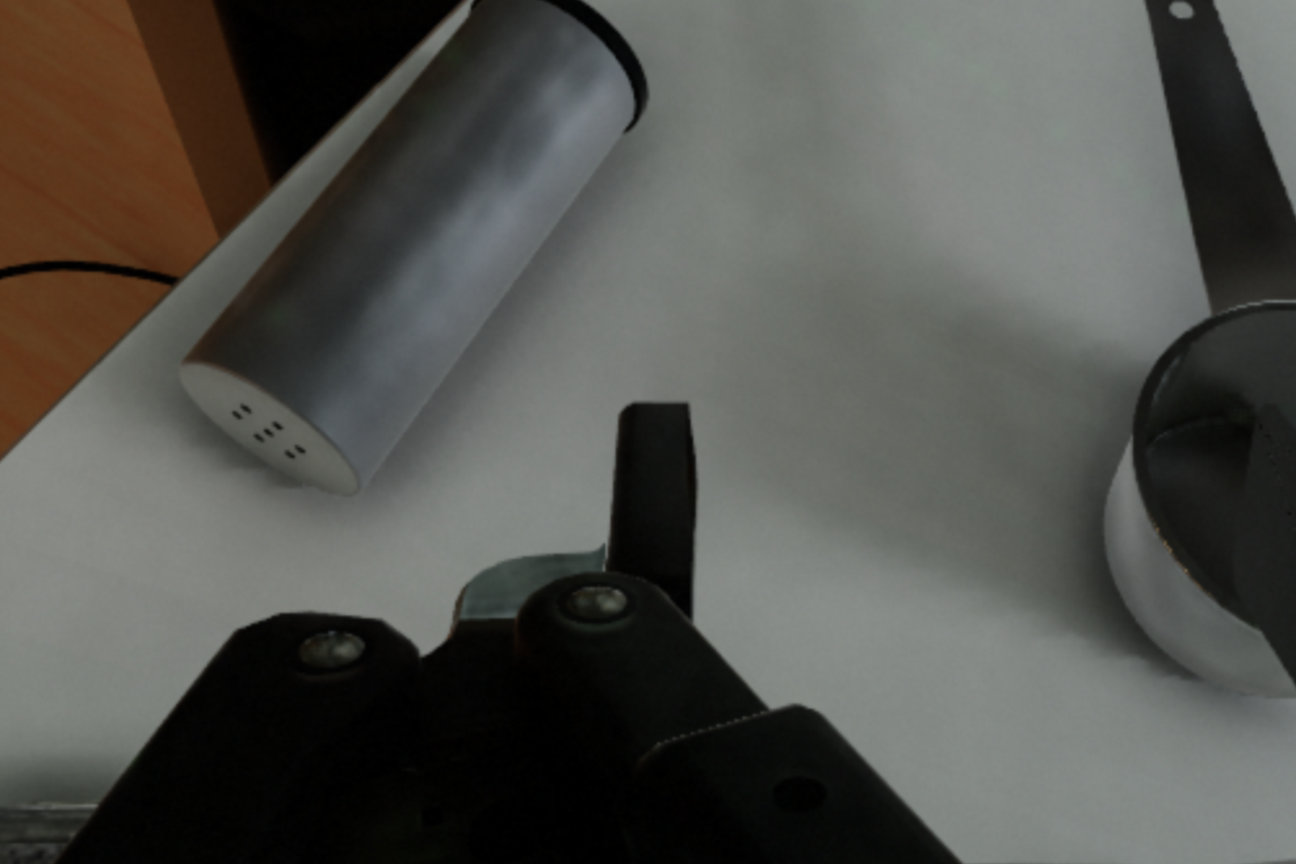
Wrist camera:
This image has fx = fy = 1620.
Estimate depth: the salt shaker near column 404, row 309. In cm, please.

23.3 cm

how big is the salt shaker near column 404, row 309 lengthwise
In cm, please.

8.3 cm

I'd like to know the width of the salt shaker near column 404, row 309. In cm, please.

3.1 cm

